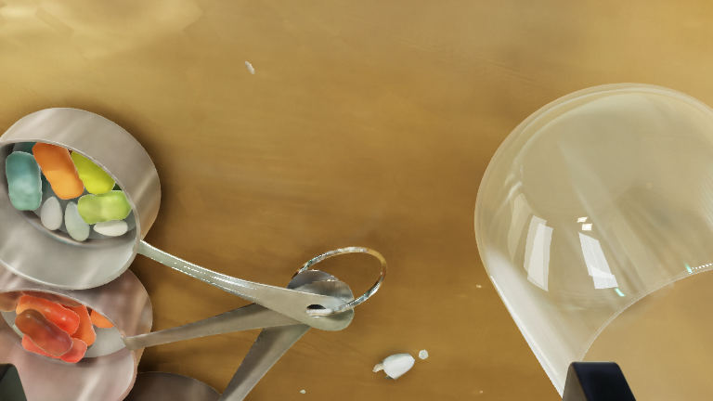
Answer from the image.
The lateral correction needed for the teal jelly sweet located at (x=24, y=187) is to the left.
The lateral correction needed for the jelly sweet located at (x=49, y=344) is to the left.
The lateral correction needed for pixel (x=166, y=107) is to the left.
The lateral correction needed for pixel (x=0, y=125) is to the left.
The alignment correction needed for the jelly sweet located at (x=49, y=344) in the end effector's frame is 11.1 centimeters to the left and 9.7 centimeters down.
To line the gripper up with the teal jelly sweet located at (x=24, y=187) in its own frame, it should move 11.1 centimeters to the left and 3.5 centimeters down.
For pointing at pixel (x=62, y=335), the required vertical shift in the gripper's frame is down.
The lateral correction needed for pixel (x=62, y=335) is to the left.
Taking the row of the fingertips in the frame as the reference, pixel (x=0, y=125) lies above it.
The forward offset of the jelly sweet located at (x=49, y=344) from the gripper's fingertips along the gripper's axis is 11.1 centimeters.
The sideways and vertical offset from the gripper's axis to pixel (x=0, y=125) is 11.9 centimeters to the left and 1.5 centimeters down.
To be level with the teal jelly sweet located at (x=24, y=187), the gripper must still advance 12.4 centimeters.
